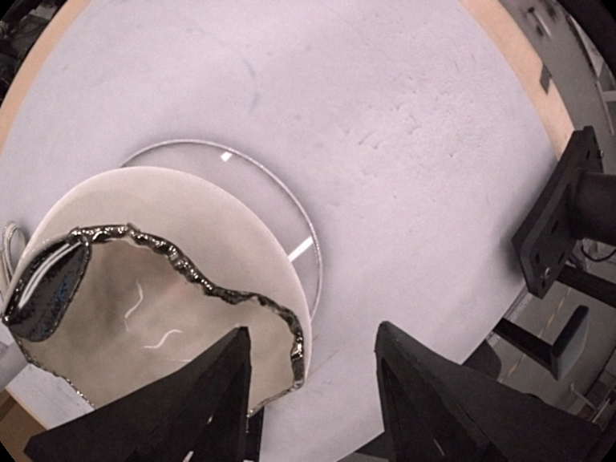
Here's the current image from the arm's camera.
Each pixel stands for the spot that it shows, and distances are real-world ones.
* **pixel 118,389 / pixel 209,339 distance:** 6.9 cm
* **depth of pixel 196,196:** 6.7 cm
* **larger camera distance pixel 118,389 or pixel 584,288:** pixel 584,288
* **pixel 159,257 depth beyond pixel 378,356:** 5.4 cm
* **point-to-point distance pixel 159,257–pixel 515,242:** 26.7 cm
